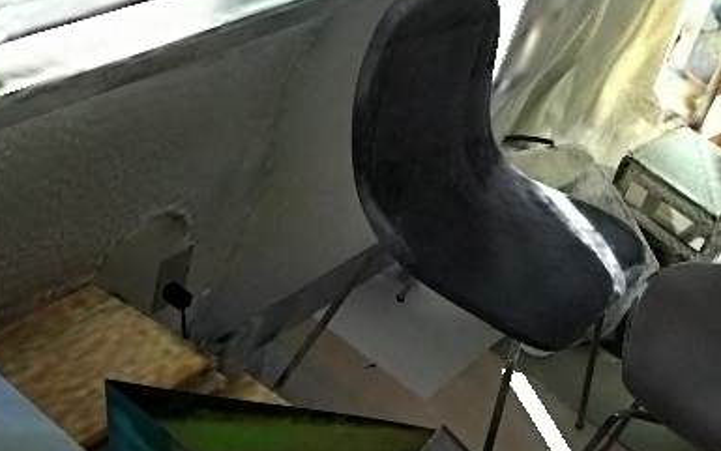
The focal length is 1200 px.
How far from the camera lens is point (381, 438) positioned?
104.3 cm

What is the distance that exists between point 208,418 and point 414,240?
1.043m

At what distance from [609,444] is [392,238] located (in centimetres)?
70.1

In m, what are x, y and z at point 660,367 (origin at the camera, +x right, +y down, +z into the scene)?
(0.436, 0.206, 1.714)

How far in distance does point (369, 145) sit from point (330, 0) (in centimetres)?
23.5

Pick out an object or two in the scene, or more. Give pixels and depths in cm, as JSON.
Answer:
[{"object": "chair", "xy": [566, 264], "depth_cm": 204.6}]

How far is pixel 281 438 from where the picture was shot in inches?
40.31

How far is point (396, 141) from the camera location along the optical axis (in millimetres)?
2018

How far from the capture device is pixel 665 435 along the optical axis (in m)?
2.450

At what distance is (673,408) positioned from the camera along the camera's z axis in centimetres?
173.6

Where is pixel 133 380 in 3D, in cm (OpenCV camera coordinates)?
(-30.2, 20.9, 164.1)

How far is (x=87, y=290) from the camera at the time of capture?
5.756 feet

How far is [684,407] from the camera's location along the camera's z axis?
1.716 metres

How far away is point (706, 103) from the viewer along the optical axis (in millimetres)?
2869
